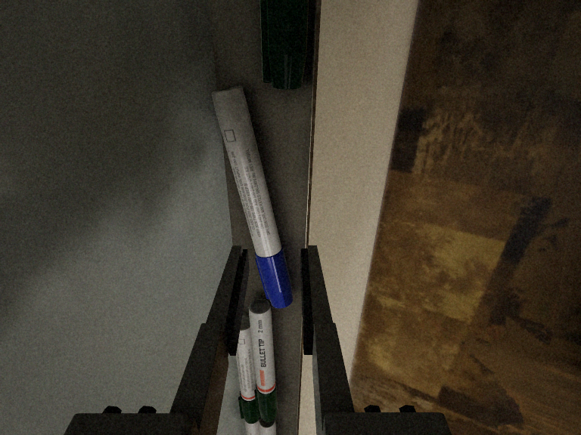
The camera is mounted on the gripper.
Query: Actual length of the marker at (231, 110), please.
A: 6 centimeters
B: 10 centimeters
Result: B: 10 centimeters
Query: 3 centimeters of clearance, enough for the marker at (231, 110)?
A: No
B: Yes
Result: B: Yes
